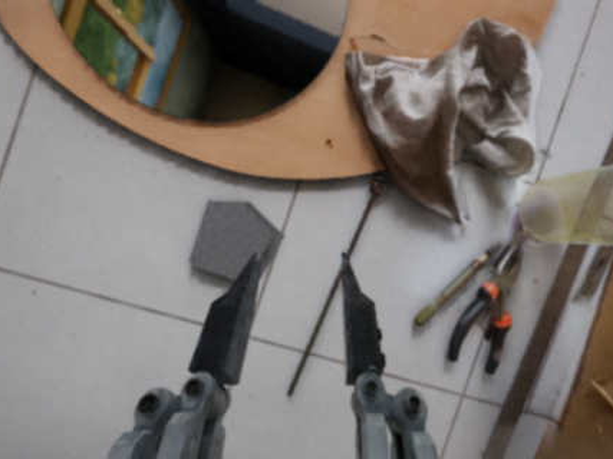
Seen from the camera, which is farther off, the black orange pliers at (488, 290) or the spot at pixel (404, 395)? The black orange pliers at (488, 290).
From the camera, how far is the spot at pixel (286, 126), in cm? Approximately 30.0 cm.
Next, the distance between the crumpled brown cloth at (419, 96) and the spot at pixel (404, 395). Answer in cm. Approximately 30.3 cm.
